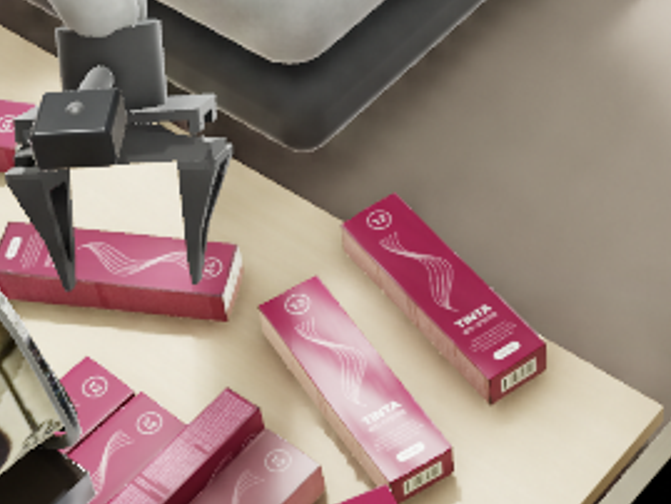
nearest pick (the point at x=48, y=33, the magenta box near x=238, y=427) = The magenta box near x=238, y=427.
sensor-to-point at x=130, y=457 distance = 121 cm.
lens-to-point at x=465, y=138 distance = 146 cm.
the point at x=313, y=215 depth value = 137 cm.
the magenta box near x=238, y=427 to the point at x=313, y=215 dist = 23 cm.
